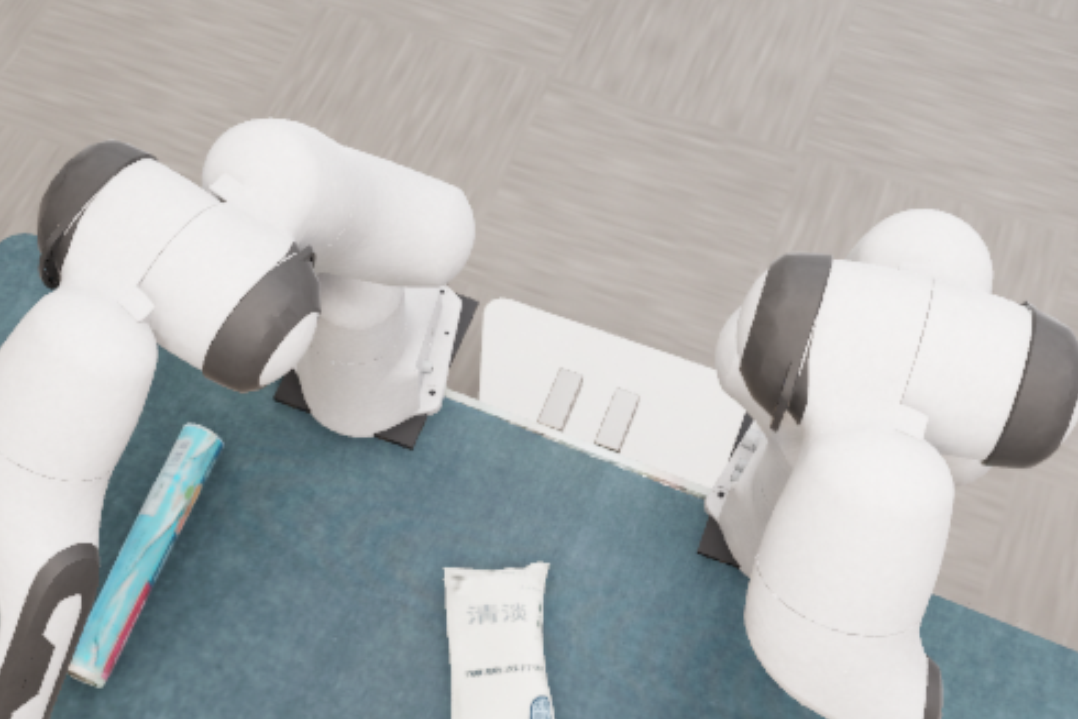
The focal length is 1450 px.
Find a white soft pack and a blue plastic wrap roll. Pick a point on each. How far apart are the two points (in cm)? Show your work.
White soft pack: at (500, 687), depth ≈ 145.5 cm
Blue plastic wrap roll: at (188, 482), depth ≈ 156.0 cm
Gap in the image plane ≈ 38.8 cm
Depth gap = 156.0 - 145.5 = 10.5 cm
Straight-line distance = √(gap in the image plane² + depth gap²) = √(38.8² + 10.5²) = 40.2 cm
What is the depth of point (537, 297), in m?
2.566
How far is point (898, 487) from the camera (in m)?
0.857
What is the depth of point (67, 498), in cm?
100.6
